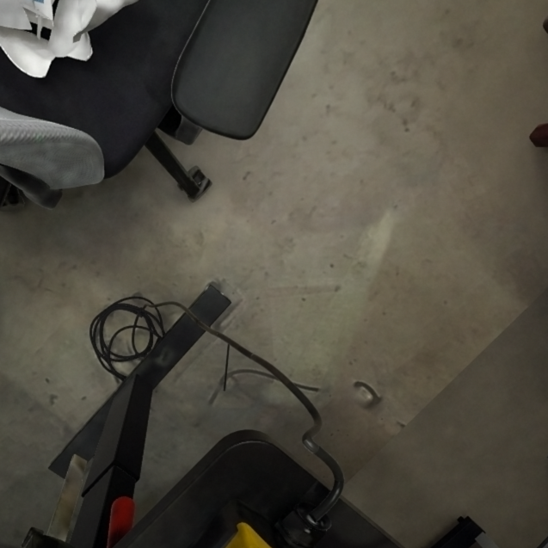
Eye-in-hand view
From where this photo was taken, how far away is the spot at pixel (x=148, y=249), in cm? 103.8 centimetres.
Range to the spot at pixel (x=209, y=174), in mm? 1039 millimetres.
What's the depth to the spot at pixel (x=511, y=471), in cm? 131.2 centimetres.
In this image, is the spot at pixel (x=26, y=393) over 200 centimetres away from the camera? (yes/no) No.
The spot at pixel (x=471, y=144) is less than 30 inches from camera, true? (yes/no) No.
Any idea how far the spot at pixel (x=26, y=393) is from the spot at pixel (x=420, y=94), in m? 1.128 metres.
